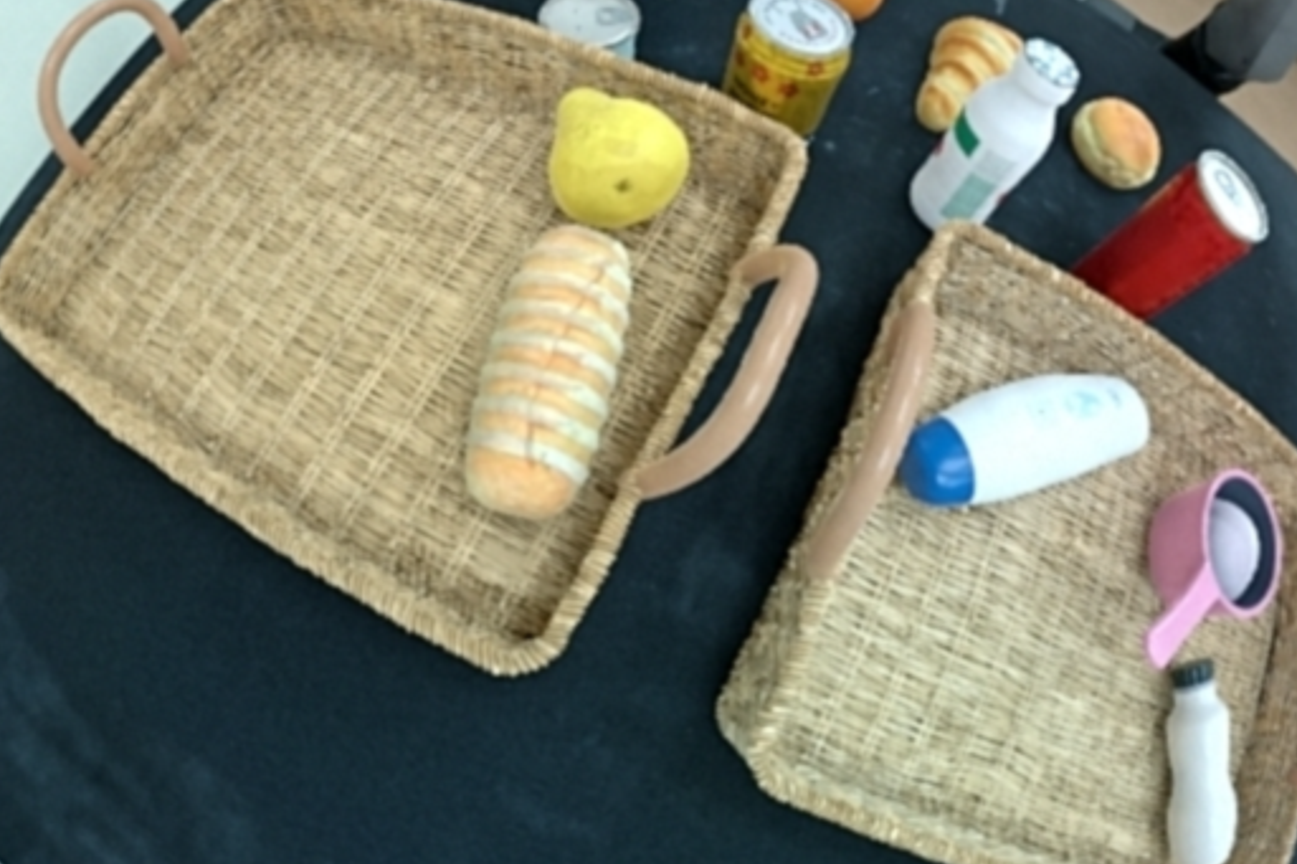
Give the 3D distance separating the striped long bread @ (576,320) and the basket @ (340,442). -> 132 mm
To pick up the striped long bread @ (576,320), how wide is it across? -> 57 mm
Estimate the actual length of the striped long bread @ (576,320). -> 135 mm
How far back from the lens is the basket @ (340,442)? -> 328 mm
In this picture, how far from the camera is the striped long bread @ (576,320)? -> 296 mm
